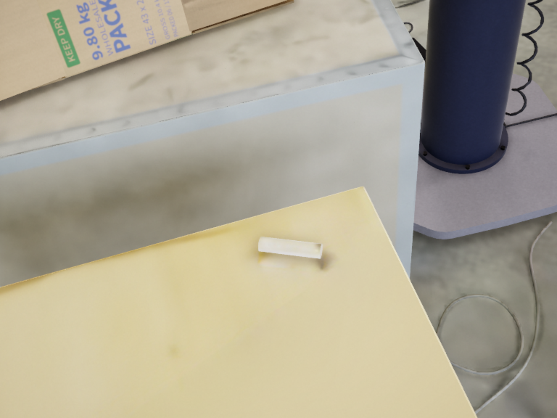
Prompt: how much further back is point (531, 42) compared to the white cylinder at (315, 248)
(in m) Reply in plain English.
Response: 1.31 metres farther.

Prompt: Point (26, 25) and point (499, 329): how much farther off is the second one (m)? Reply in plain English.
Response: Approximately 0.60 metres.

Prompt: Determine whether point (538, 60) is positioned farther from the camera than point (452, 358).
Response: Yes.

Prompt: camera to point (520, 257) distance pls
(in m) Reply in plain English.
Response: I'd say 1.57 metres.

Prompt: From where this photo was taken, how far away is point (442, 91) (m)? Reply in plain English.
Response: Point (442, 91) sits about 1.54 metres away.

